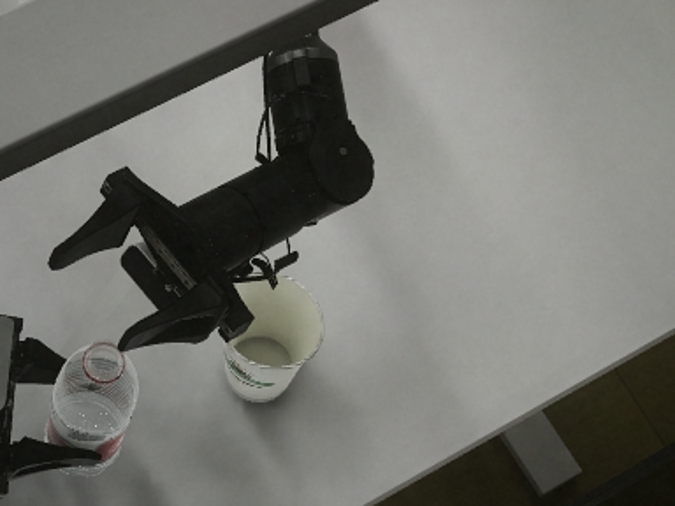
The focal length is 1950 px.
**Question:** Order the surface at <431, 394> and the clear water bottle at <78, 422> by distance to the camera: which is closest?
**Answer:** clear water bottle at <78, 422>

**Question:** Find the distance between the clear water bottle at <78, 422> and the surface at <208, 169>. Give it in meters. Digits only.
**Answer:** 0.36

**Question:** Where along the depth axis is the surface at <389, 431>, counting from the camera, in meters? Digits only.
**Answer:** 1.68

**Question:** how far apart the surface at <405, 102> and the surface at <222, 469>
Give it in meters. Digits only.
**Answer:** 0.40

